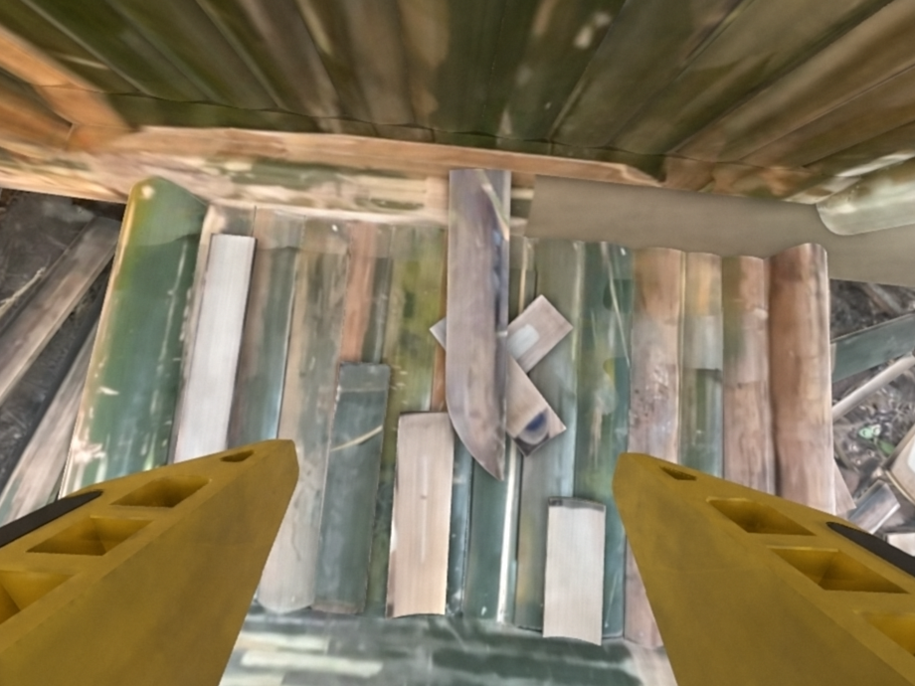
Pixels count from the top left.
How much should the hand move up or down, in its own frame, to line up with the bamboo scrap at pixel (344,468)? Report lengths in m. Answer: down by 0.178
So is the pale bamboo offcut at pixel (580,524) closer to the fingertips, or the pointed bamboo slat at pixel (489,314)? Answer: pointed bamboo slat
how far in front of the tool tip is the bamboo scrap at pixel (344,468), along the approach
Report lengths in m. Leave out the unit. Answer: 0.157
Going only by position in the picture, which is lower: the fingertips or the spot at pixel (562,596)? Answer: The spot at pixel (562,596)
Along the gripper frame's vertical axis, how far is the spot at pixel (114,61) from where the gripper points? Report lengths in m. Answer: up by 0.145
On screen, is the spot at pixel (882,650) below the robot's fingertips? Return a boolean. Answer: True
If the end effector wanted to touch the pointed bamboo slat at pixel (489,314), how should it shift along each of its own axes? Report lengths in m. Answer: right by 0.029, down by 0.045 and forward by 0.206
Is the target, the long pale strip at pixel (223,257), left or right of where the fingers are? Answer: left
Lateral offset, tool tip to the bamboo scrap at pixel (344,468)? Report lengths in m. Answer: left by 0.101
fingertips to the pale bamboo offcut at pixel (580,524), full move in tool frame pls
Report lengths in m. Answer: right by 0.116, down by 0.231 and forward by 0.150
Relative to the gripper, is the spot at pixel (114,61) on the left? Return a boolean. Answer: True
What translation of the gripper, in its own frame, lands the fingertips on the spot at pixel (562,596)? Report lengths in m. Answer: right by 0.098, down by 0.287 and forward by 0.123
